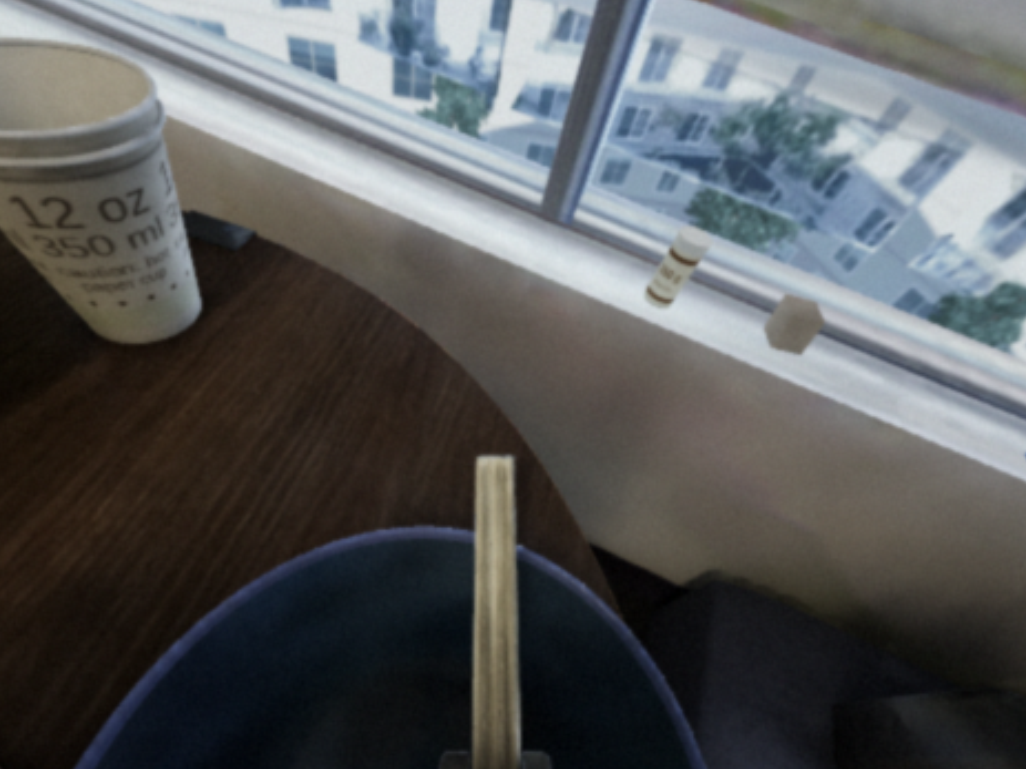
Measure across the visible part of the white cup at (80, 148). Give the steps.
Real span ≈ 9.4 cm
Endpoints: (0, 228), (152, 78)
Span in the image = √((152 − 0)² + (228 − 78)²) = 214 px
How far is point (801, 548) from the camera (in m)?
0.933
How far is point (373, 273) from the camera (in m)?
0.842
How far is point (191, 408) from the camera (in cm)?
25.0
